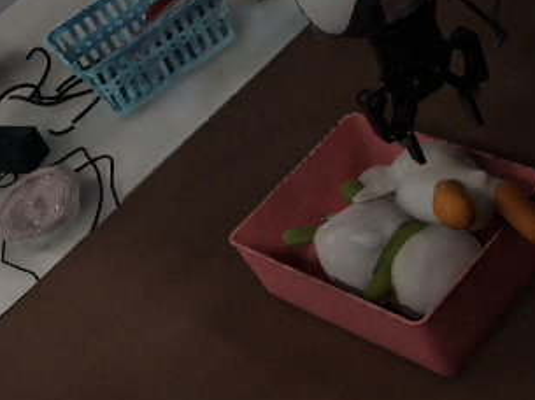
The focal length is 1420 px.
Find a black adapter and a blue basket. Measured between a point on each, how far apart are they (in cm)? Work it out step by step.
Black adapter: pixel (7, 148), depth: about 217.3 cm
Blue basket: pixel (127, 95), depth: about 225.7 cm
Difference across the image: about 19.0 cm
Depth difference = 225.7 - 217.3 = 8.4 cm
Distance = sqrt(difference across the image^2 + depth difference^2) = sqrt(19.0^2 + 8.4^2) = 20.8 cm
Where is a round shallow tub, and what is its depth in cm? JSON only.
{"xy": [41, 214], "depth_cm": 203.5}
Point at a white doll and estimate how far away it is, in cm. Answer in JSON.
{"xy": [458, 193], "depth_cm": 148.2}
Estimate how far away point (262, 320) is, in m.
1.732
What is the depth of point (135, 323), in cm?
181.7
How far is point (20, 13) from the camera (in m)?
2.625
